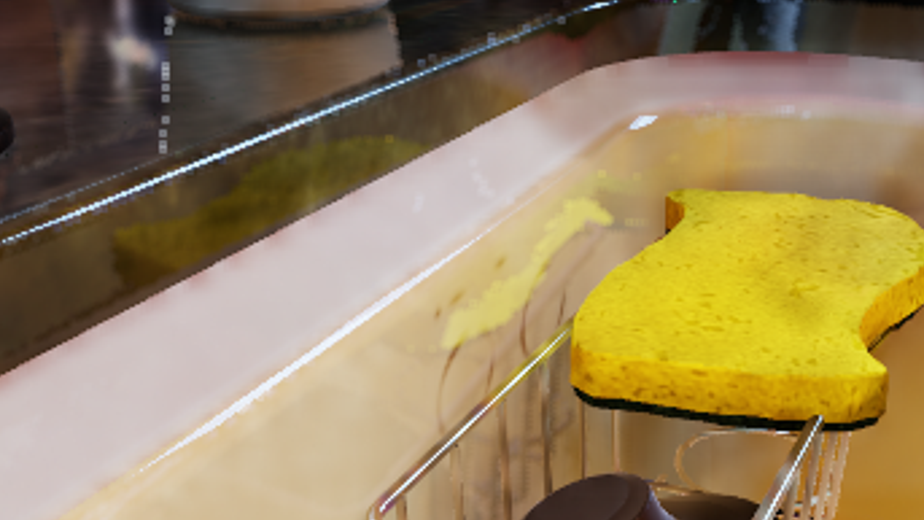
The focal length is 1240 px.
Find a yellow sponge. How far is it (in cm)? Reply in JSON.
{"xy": [677, 319], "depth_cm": 29.7}
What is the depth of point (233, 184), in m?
0.218
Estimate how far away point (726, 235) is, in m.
0.348
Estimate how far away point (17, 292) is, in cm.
17.6
